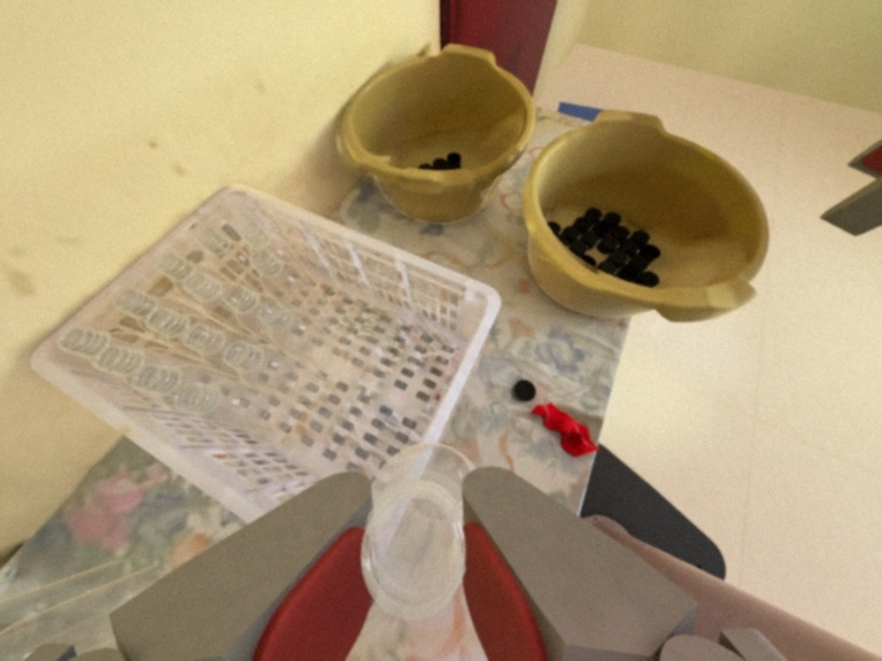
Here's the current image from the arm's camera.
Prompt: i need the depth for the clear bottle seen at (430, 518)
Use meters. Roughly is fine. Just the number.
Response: 0.21

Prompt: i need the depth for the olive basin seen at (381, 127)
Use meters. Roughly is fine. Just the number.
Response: 0.60

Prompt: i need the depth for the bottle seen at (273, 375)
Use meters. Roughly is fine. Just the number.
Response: 0.31

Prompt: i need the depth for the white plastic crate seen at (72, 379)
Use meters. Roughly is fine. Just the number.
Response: 0.28

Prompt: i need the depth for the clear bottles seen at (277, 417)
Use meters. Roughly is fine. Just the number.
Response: 0.36

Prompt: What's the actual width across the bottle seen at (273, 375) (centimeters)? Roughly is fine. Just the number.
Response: 5

